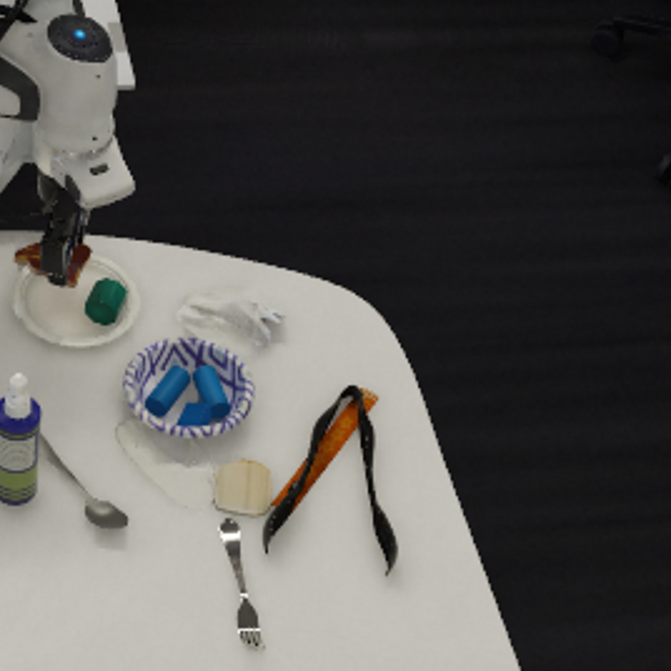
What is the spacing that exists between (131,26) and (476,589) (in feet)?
6.546

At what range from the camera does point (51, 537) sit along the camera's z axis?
2170mm

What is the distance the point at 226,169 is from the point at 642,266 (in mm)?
790

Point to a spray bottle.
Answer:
(8, 436)

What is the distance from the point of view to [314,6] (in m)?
4.039

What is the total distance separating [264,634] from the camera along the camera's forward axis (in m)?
2.129

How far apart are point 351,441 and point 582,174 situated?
1.631 m

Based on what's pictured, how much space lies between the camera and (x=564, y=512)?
10.734 ft

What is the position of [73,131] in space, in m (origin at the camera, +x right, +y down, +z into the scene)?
(-0.282, -0.220, 2.157)

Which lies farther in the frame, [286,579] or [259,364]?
[259,364]

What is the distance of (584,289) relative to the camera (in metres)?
3.625

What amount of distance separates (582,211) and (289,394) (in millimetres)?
1525

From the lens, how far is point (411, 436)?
234.6 cm

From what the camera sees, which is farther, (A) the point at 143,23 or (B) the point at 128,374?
(A) the point at 143,23

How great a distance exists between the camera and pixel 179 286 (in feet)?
8.030

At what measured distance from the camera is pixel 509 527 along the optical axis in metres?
3.233

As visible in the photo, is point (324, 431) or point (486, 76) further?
point (486, 76)

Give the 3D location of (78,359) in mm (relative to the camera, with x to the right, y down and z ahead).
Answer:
(-303, 28, 2345)
